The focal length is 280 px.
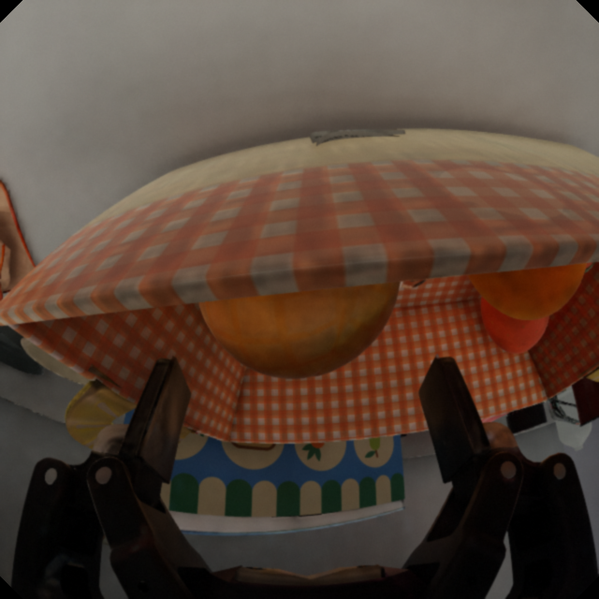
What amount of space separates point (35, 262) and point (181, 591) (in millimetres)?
264

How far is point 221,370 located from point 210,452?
79 millimetres

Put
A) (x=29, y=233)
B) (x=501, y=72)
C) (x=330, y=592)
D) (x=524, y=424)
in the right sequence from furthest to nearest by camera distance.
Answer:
(x=524, y=424) > (x=29, y=233) > (x=501, y=72) > (x=330, y=592)

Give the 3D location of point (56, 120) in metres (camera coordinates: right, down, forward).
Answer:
(-0.124, -0.092, 0.084)

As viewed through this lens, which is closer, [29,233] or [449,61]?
[449,61]

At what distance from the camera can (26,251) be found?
0.492 ft

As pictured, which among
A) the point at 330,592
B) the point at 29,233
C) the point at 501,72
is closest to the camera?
the point at 330,592

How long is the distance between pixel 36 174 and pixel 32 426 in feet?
1.577

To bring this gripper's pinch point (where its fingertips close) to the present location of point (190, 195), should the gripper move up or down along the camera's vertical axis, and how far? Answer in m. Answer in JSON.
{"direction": "up", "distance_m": 0.045}

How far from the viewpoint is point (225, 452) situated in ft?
0.644

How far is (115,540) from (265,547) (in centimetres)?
48.9

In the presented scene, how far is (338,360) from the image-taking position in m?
0.090

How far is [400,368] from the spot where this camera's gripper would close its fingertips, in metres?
0.116

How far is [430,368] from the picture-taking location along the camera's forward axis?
87 millimetres

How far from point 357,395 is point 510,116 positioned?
0.194m

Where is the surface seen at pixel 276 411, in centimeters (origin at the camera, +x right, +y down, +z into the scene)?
(-1.6, 8.0, 19.0)

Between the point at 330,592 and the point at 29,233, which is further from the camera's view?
the point at 29,233

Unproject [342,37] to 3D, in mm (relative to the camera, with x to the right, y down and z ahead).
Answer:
(16, -100, 73)

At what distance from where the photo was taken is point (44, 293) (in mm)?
41

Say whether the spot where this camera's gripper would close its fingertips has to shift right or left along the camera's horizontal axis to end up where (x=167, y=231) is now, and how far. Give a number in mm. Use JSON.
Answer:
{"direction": "left", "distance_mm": 27}

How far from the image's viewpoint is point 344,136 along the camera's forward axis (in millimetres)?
90

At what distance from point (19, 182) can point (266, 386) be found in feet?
0.756

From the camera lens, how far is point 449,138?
0.261ft

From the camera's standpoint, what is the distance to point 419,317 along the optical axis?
0.201 m

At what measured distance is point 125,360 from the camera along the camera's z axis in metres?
0.101

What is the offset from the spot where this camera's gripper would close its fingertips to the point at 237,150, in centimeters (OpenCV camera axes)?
(-3.1, -8.8, 1.5)
